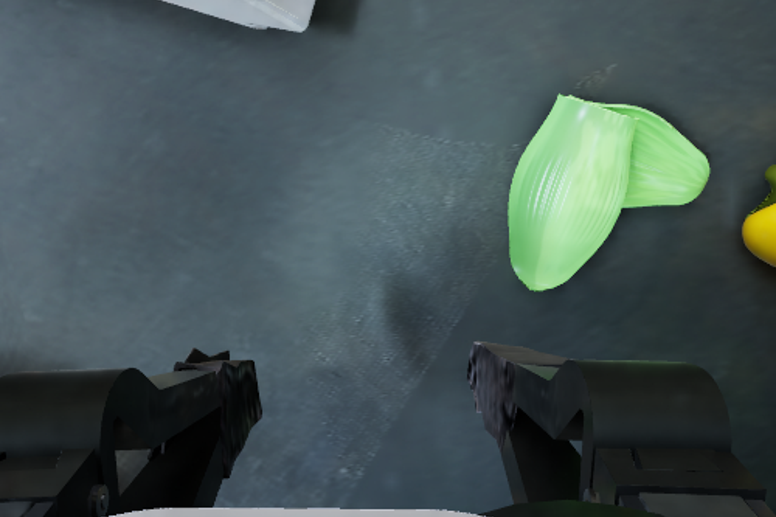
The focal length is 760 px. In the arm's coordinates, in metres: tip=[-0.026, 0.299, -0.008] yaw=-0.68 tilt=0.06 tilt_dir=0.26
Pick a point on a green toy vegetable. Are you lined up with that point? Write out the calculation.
Green toy vegetable: at (575, 205)
Spot straight below the gripper: (364, 322)
Gap right in the picture ≈ 0.068 m
Gap up in the picture ≈ 0.040 m
Picture right, in the arm's axes = (cos(yaw), sin(yaw)) = (cos(-0.68), sin(-0.68)) = (0.778, -0.629)
Picture up, in the arm's axes = (-sin(yaw), cos(yaw)) = (0.629, 0.778)
Move = gap right × picture right + gap up × picture up = 0.068 × (0.778, -0.629) + 0.040 × (0.629, 0.778) = (0.078, -0.012) m
Goal = tip + move = (-0.026, 0.299) + (0.078, -0.012) = (0.052, 0.287) m
Length of the move = √(0.078² + (-0.012)²) = 0.079 m
Lined up (within 0.02 m)? 0.079 ≥ 0.02, so no
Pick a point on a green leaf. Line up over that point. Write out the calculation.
Green leaf: at (658, 179)
Spot straight below the gripper: (364, 322)
Gap right in the picture ≈ 0.098 m
Gap up in the picture ≈ 0.049 m
Picture right, in the arm's axes = (cos(yaw), sin(yaw)) = (cos(-0.68), sin(-0.68)) = (0.778, -0.629)
Picture up, in the arm's axes = (-sin(yaw), cos(yaw)) = (0.629, 0.778)
Move = gap right × picture right + gap up × picture up = 0.098 × (0.778, -0.629) + 0.049 × (0.629, 0.778) = (0.107, -0.024) m
Goal = tip + move = (-0.026, 0.299) + (0.107, -0.024) = (0.081, 0.275) m
Length of the move = √(0.107² + (-0.024)²) = 0.110 m
Already lined up (within 0.02 m)? 0.110 ≥ 0.02, so no
